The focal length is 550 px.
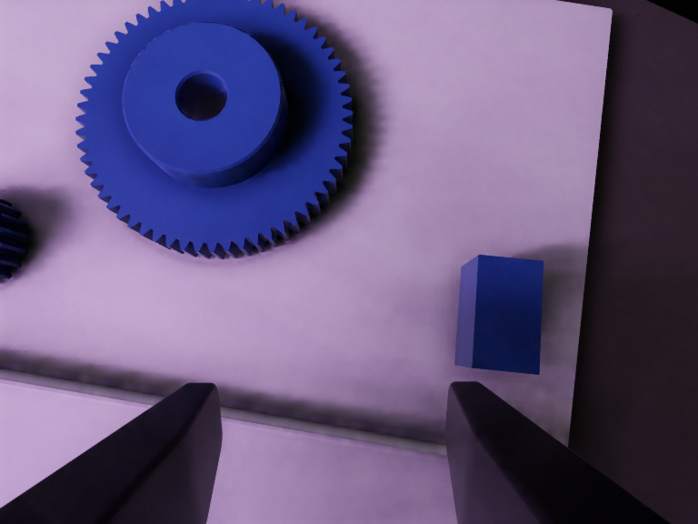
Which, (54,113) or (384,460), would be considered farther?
(54,113)

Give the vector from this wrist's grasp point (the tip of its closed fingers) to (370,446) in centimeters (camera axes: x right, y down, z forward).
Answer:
(0.6, 1.4, 2.9)

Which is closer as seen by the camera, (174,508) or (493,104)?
(174,508)

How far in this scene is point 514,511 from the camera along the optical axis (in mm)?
52

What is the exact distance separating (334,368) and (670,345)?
8.1 centimetres

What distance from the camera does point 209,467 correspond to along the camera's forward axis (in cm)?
7.3

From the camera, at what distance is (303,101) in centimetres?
12.5

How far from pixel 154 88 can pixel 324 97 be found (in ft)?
0.120

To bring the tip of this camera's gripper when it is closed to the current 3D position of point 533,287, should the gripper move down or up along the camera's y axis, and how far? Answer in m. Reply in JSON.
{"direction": "up", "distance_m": 0.018}

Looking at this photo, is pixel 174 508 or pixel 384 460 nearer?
pixel 174 508

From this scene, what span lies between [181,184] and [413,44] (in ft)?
0.218

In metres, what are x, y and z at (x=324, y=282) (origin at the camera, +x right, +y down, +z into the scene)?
(-0.006, 0.005, 0.128)

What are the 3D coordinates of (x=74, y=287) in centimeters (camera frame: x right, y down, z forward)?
(-6.4, 0.6, 12.8)

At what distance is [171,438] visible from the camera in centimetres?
6.1

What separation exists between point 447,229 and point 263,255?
4.4 cm

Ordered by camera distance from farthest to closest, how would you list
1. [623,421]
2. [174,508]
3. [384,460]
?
[623,421] → [384,460] → [174,508]

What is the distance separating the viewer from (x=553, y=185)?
13.2 cm

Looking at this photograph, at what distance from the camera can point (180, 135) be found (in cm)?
11.2

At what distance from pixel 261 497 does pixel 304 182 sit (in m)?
0.065

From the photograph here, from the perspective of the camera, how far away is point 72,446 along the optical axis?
4.31 inches

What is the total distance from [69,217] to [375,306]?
0.075 meters

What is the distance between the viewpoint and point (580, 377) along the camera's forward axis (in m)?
0.131

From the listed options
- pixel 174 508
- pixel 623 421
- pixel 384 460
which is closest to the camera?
pixel 174 508

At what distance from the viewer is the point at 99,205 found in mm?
131

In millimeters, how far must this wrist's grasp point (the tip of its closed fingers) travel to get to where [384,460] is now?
35

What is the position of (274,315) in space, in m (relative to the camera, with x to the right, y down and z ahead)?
(-0.017, 0.012, 0.127)

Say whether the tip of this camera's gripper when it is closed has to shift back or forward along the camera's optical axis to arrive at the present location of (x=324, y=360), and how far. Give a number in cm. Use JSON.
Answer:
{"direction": "forward", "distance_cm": 4.5}
